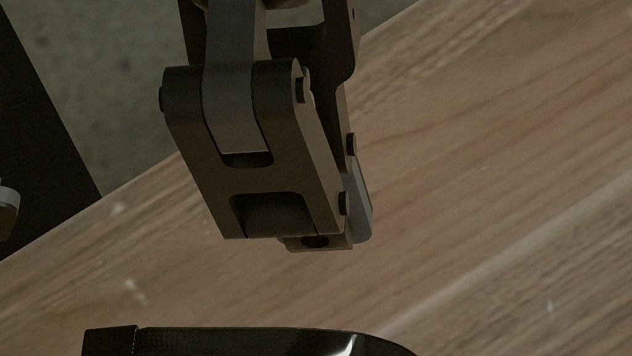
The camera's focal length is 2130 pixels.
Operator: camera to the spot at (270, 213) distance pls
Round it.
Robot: Approximately 43 cm.
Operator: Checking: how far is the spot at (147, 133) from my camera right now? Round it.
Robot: Looks like 186 cm.
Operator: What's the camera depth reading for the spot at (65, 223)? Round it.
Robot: 79 cm or so.
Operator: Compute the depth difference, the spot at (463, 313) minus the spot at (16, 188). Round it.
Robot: Estimated -40 cm.
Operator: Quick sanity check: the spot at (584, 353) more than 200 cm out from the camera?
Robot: No.
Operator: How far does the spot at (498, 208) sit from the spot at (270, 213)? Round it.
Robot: Around 34 cm, point to point.
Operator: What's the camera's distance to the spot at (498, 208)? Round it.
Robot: Somewhere near 76 cm.
